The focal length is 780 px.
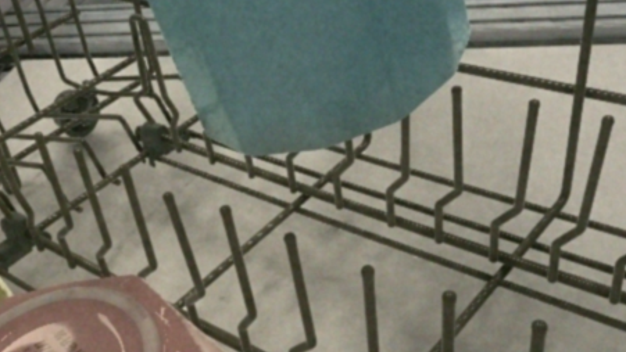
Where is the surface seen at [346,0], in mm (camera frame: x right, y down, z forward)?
(7, -41, 191)

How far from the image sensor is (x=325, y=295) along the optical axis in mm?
399

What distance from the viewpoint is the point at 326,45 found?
195 mm

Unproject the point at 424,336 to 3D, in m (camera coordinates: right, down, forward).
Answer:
(0.051, 0.075, 0.371)

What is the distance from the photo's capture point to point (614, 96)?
13.60 inches

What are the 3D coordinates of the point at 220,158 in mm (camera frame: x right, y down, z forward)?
(-52, -9, 428)

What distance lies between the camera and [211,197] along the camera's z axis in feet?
1.58

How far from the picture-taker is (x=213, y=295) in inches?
15.92

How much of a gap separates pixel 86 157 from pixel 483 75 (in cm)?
28.6

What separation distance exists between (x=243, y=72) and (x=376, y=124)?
0.04m

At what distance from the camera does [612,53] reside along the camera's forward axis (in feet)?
1.95

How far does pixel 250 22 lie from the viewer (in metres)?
0.19

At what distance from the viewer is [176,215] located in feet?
0.89

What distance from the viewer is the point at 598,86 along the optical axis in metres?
0.56
